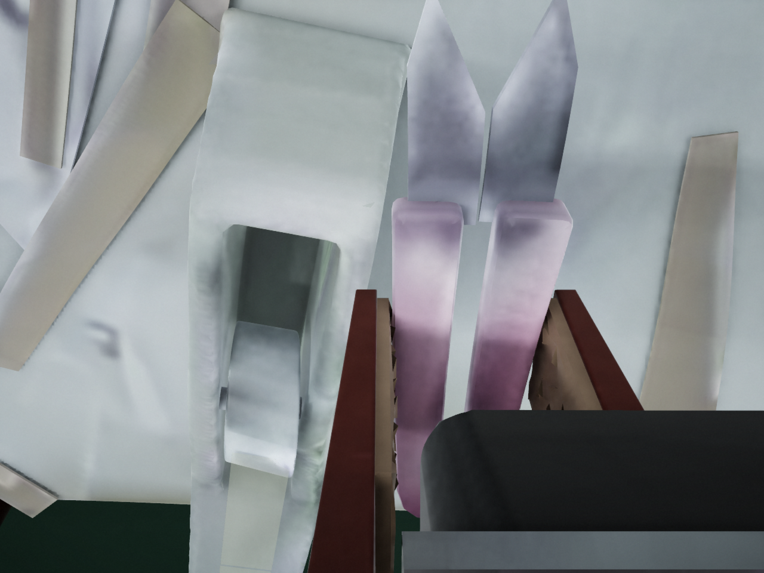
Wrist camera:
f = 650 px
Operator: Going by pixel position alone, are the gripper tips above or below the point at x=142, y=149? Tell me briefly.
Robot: In the image, the gripper tips are below the point at x=142, y=149.
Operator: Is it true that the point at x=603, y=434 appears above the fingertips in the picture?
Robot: No.
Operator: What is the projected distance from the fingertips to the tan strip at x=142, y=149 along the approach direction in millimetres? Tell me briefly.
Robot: 140 mm in the pointing direction.
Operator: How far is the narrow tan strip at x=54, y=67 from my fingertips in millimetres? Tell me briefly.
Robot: Roughly 189 mm.
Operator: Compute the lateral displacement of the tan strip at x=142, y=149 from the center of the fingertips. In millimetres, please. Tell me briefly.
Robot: Just about 103 mm left.
